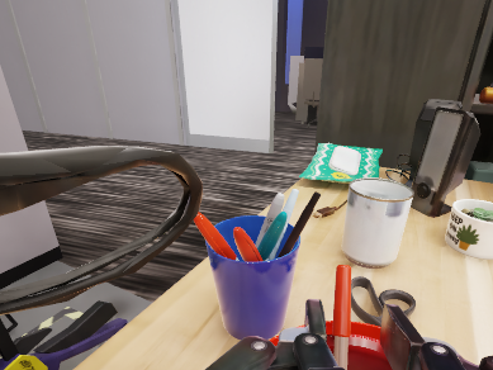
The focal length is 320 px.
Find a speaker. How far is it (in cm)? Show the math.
Pixel: (446, 140)
Edge pixels: (427, 216), (461, 110)
Apparent span = √((461 − 427)² + (216 − 110)²) = 111 px
Physical span ≈ 17.0 cm
Distance from the camera = focal length × physical span / apparent span = 320 × 17.0 / 111 = 49.0 cm
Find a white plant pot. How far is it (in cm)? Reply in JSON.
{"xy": [467, 231], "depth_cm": 41.8}
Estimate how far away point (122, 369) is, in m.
0.264
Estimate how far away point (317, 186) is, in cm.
65.2
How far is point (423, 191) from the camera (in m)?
0.534
